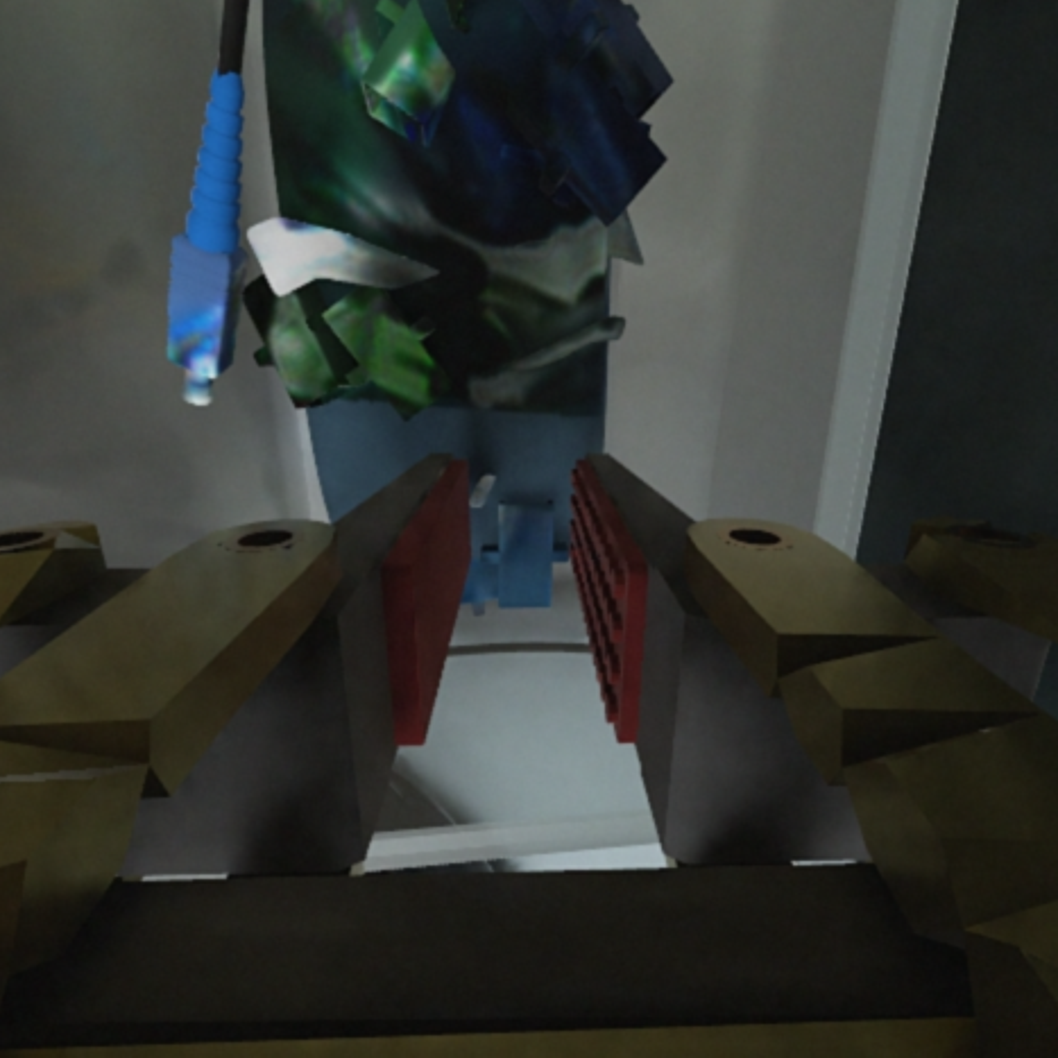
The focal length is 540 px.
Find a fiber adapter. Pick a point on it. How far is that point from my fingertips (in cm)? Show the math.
Where the fingertips would meet: at (519, 514), depth ≈ 10.7 cm
Fiber adapter: at (524, 540), depth ≈ 12.5 cm
Forward = object depth - fingertip depth = 12.5 - 10.7 = 1.8 cm
Right of the fingertips ≈ 0.0 cm
Down from the fingertips ≈ 0.6 cm
Total distance = sqrt(forward^2 + right^2 + down^2) = sqrt(1.8^2 + 0.0^2 + 0.6^2) = 1.9 cm
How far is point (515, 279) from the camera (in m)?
0.112
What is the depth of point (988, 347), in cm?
6.3
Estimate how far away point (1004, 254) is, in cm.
6.2
